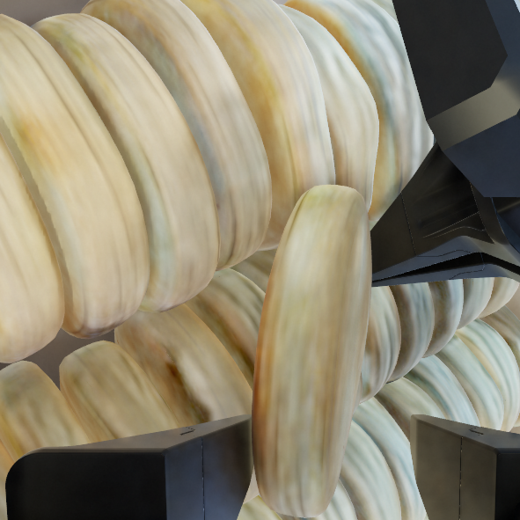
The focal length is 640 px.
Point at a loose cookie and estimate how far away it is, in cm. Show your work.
Pixel: (293, 460)
Endpoints: (282, 513), (337, 184)
Span in the image = sqrt((337 - 282)**2 + (513 - 184)**2) = 334 px
Real span ~ 9.1 cm
Depth = focal length * real span / span in the image = 640 * 9.1 / 334 = 17.4 cm
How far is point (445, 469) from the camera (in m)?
0.146
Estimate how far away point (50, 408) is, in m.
0.213
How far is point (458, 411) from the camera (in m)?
0.371
